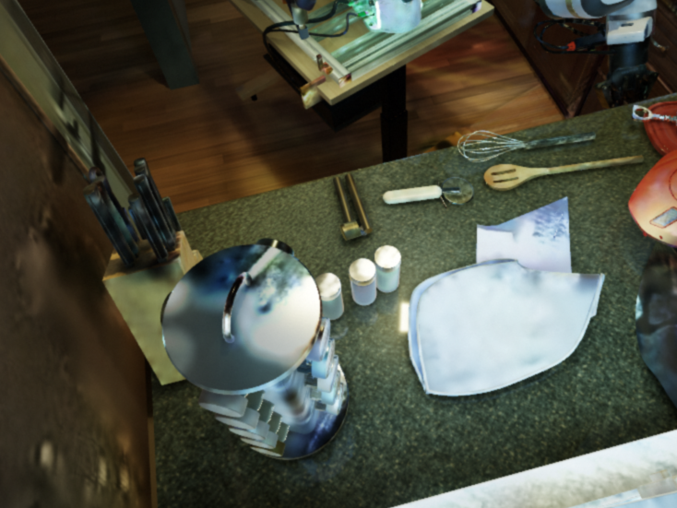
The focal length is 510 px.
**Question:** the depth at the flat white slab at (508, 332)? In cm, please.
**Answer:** Around 80.2 cm.

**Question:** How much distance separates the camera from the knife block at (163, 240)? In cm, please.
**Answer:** Around 69.4 cm.

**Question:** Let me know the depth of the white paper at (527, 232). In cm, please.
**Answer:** Around 91.7 cm.

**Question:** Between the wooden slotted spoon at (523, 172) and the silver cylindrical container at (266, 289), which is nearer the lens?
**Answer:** The silver cylindrical container.

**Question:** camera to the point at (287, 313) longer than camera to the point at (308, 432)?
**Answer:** No.

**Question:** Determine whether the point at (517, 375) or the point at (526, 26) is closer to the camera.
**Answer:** The point at (517, 375).

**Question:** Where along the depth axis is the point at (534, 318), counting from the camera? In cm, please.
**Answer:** Around 80.8 cm.

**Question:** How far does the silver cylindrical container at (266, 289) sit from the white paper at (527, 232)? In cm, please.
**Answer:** Around 57.9 cm.

